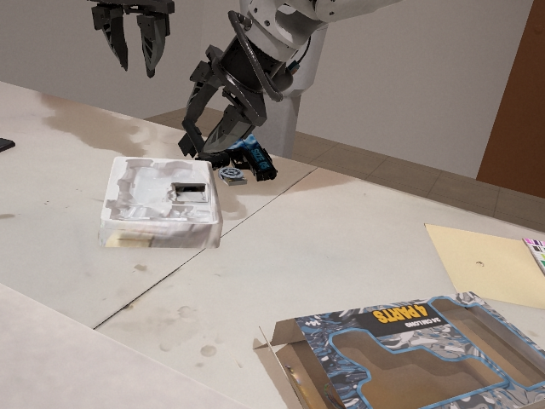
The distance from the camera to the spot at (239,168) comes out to 925 millimeters.
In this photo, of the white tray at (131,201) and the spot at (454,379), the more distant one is the white tray at (131,201).
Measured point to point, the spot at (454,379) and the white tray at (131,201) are 468 millimeters apart.
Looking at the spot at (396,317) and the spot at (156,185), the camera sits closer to the spot at (396,317).
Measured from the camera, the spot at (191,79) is 702 millimeters away.
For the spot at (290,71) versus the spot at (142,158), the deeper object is the spot at (142,158).
